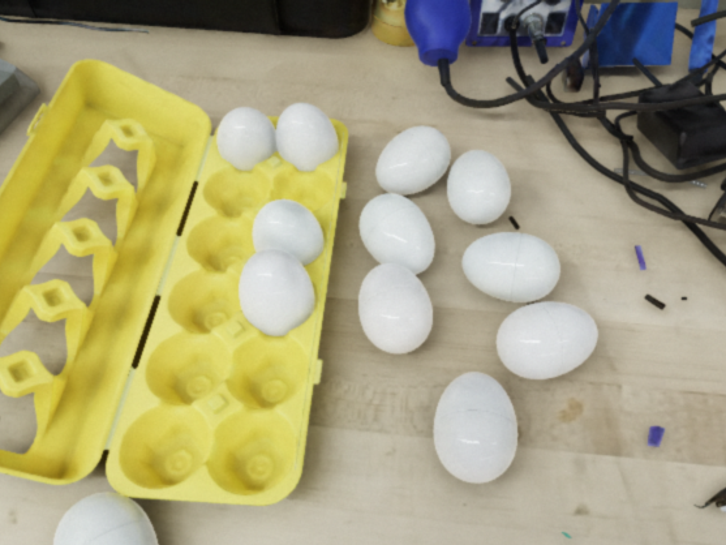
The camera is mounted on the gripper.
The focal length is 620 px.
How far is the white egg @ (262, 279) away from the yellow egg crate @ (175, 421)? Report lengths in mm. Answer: 94 mm
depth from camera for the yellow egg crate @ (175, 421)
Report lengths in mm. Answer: 351 mm
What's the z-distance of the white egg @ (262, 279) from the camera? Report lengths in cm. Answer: 35.3 cm
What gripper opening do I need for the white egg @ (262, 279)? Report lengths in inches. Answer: 1.8 in
